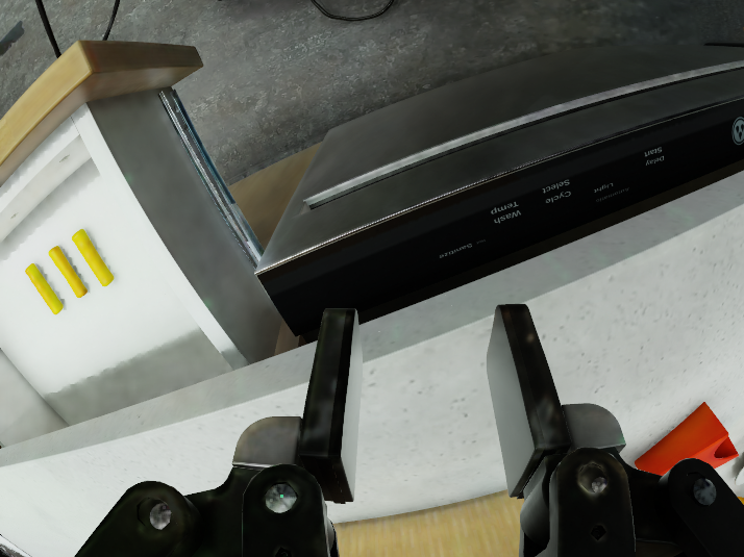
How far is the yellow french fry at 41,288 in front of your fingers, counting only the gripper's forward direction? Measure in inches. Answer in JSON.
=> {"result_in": 5.5}
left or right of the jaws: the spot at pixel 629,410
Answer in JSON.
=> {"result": "right"}
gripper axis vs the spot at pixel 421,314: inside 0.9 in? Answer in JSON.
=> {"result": false}
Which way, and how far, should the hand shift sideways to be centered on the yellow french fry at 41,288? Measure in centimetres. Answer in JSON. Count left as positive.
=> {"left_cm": 34.3}
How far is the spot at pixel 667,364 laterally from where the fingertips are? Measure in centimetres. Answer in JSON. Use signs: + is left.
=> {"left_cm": -14.3}
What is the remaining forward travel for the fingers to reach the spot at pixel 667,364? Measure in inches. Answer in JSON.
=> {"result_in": 2.0}
